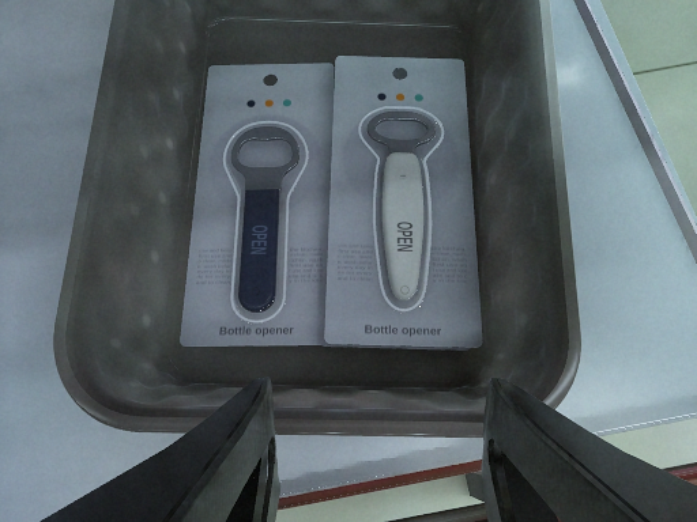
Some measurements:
depth reading for pixel column 470, row 169: 0.257 meters
deeper of the white handled packaged bottle opener near column 379, row 263 and pixel column 210, row 26: pixel column 210, row 26
farther target (pixel column 135, row 371, pixel column 494, row 23): pixel column 494, row 23
